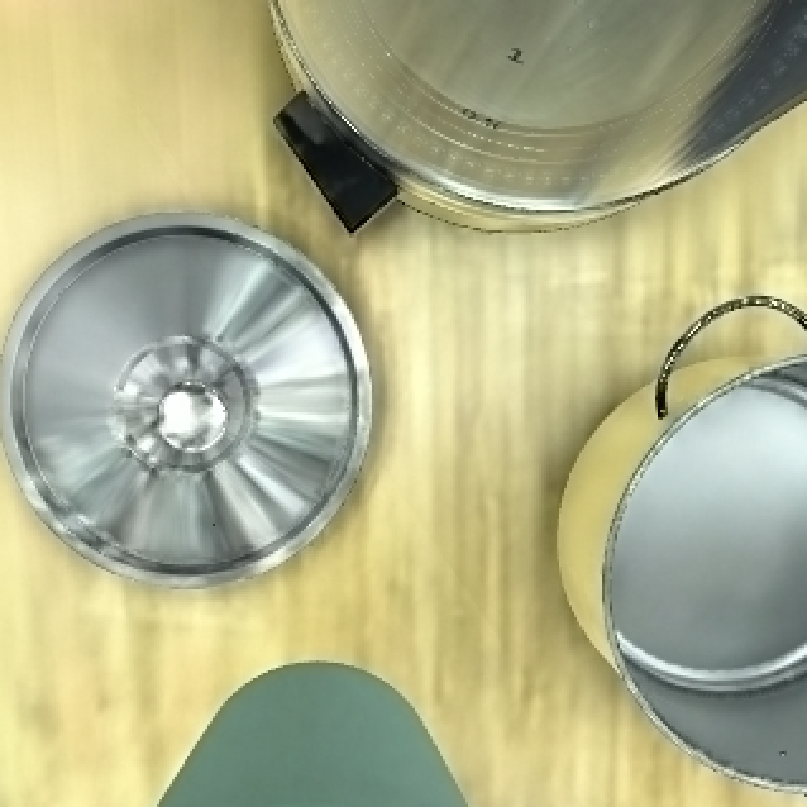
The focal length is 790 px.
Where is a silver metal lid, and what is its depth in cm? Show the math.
Position in the image: (178, 360)
Opposite edges: (50, 265), (318, 533)
Apparent size = sqrt((318 - 50)^2 + (533 - 265)^2) = 379 px
Physical size: about 11.8 cm
Distance = focal length * physical size / apparent size = 790 * 11.8 / 379 = 24.6 cm
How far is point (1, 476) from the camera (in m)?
0.260
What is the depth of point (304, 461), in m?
0.252
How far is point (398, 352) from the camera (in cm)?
25.5
